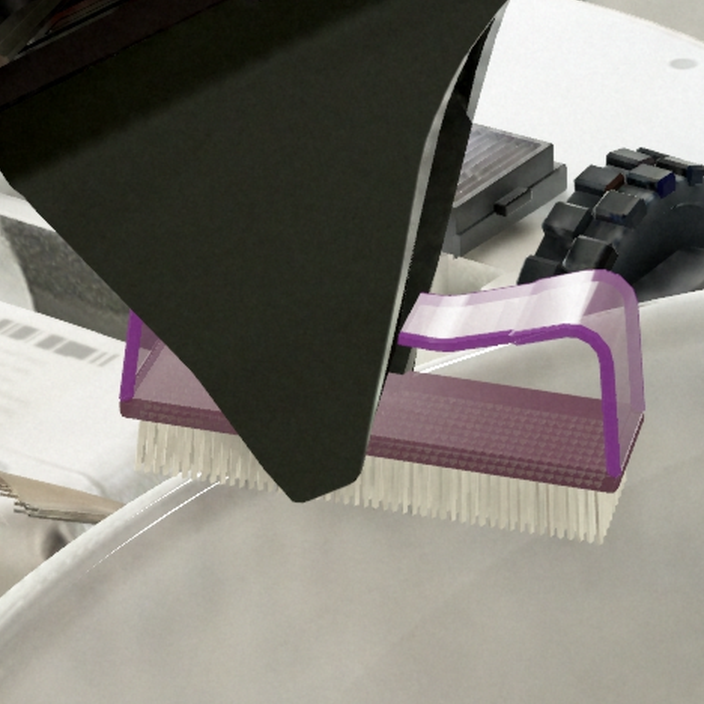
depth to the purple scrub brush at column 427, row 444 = 515 mm
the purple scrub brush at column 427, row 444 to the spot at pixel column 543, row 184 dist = 282 mm
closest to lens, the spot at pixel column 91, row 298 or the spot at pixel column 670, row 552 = the spot at pixel column 670, row 552
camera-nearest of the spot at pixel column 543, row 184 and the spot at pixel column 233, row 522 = the spot at pixel column 233, row 522
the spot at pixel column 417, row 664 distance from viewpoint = 593 mm
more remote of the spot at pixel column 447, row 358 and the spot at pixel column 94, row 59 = the spot at pixel column 447, row 358
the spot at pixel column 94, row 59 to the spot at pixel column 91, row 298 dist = 346 mm
